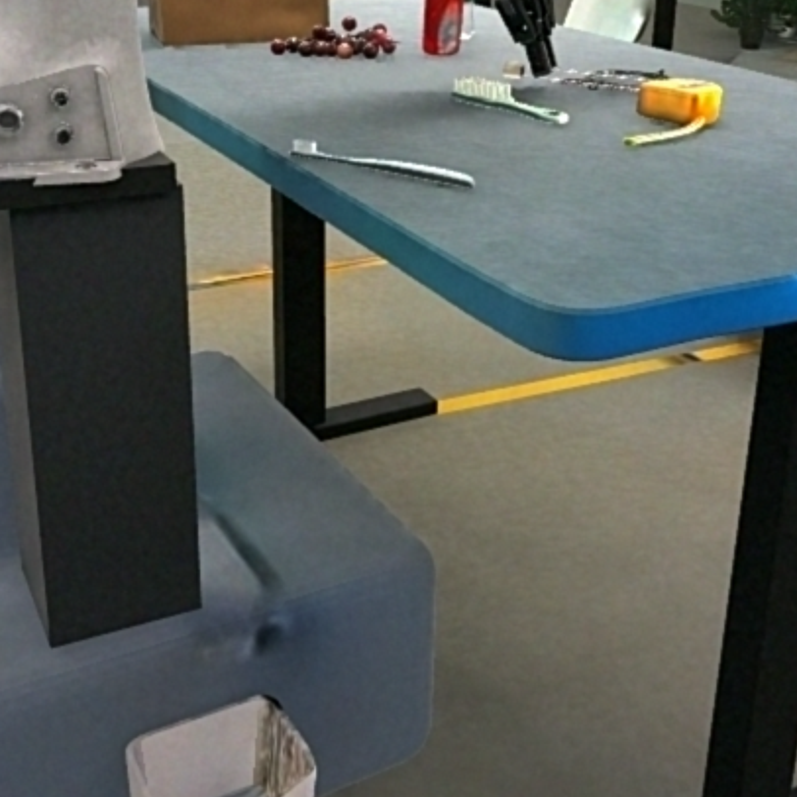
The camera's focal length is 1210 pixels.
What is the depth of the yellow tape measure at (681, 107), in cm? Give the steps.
True span ≈ 8.3 cm
Endpoints: (638, 113), (720, 102)
Span in pixels = √((720 − 638)² + (113 − 102)²) = 83 px
Distance from the camera = focal length × true span / span in pixels = 1210 × 8.3 / 83 = 121.0 cm
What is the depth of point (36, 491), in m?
1.026
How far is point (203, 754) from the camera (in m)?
1.138
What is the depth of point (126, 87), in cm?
96.6
